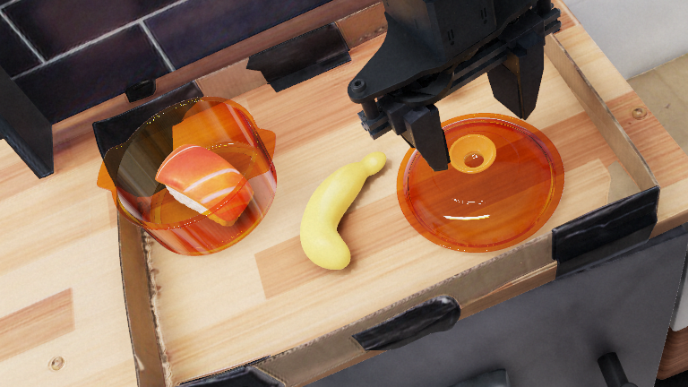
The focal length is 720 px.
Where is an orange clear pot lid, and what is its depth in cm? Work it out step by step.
Position in the image: (491, 196)
Edges: (395, 182), (564, 182)
Span in pixels = 564 − 395 = 169 px
Real span ≈ 8.5 cm
Distance = focal length × real span ÷ span in pixels = 720 × 8.5 ÷ 169 = 36.2 cm
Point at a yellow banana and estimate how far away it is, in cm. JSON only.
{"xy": [334, 198], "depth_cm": 37.5}
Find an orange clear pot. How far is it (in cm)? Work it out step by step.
Position in the image: (202, 236)
Edges: (138, 225), (257, 126)
Span in pixels = √((257 − 138)² + (225 − 126)²) = 155 px
Real span ≈ 8.1 cm
Distance = focal length × real span ÷ span in pixels = 720 × 8.1 ÷ 155 = 37.6 cm
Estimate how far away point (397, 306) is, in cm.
32.4
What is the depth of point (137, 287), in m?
0.384
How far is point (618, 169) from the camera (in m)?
0.354
